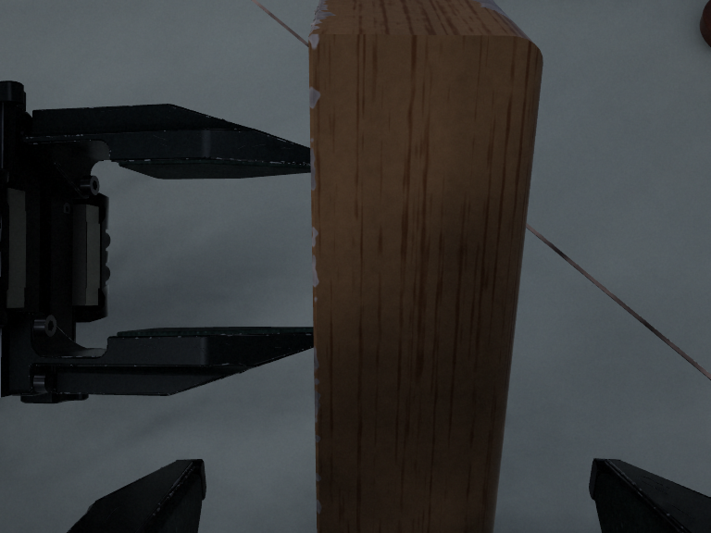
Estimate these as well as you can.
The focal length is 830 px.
How much farther forward along the approach axis is the point at 663,199 than the fingertips? [inches] Leave out the unit.
13.7
What's the sideways correction so the jaws line up with the point at 18,529? [inches] Leave out the unit. Use signs: + is left.
5.6
how far forward along the approach axis is the point at 575,477 relative to the finger tips
[inches] Leave out the unit.
7.4
Q: lateral offset of the point at 663,199 from the end effector's fingertips. [inches] Leave out the unit. Count left as positive.
-6.5
In the wrist camera image, what side-to-side and up-down translation aligns the tool tip with the point at 575,477? [inches] Leave out the unit. Use signs: + is left and down.
-3.4, 6.1
